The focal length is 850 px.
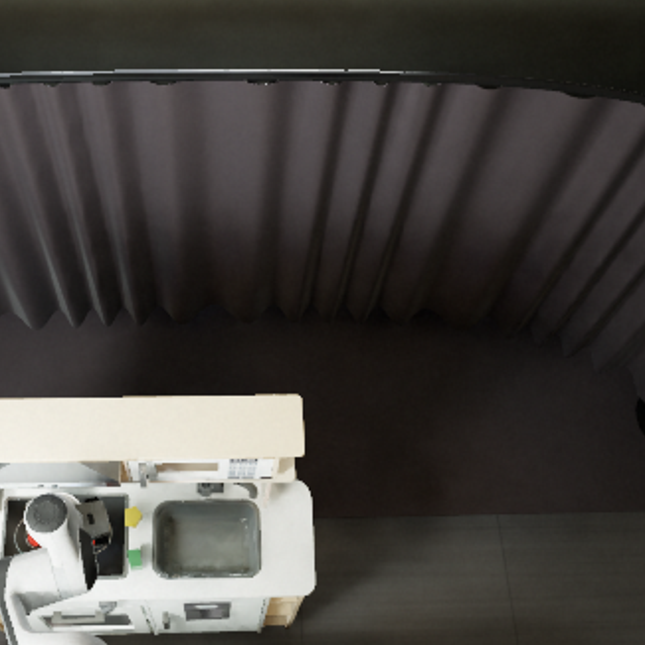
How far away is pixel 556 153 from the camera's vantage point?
6.898 ft

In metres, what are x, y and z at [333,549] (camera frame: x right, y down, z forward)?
(0.028, 0.658, 2.417)

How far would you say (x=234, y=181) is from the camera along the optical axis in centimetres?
218.2

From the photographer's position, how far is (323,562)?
2393 mm

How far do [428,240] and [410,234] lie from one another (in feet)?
0.233

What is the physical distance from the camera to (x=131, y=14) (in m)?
2.326

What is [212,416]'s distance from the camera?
1.554 m

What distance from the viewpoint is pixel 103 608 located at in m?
1.797

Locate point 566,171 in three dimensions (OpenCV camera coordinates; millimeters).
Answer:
(597, -368, 2203)

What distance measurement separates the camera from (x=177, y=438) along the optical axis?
5.002 ft

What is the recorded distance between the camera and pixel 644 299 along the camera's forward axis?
8.221 feet

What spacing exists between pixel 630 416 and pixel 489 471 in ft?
1.652

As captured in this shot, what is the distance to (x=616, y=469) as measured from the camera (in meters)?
2.638

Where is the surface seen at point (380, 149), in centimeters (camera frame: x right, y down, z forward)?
(13.6, -42.0, 214.7)
